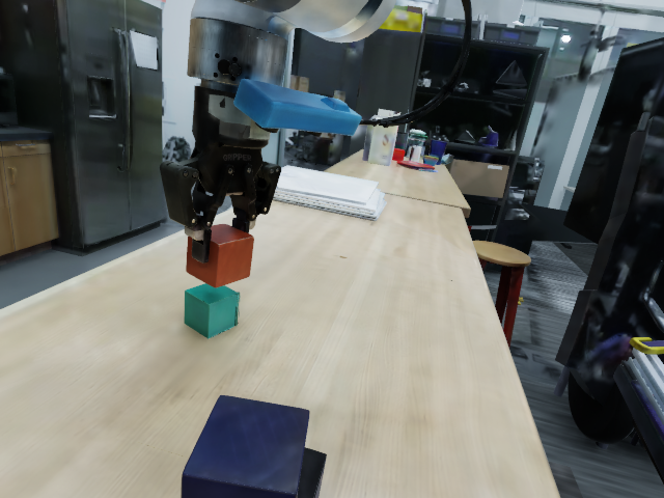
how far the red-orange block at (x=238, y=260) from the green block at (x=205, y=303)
6.3 centimetres
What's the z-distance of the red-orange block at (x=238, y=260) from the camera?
42.5 centimetres
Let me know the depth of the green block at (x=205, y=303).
43.8 centimetres
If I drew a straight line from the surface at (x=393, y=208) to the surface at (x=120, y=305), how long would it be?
89.1 centimetres
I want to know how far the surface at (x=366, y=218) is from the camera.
104.2 centimetres
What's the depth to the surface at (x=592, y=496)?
154.1 centimetres
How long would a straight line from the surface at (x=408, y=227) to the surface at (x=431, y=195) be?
52.8 centimetres
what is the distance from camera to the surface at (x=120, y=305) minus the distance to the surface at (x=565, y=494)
-104.2 centimetres
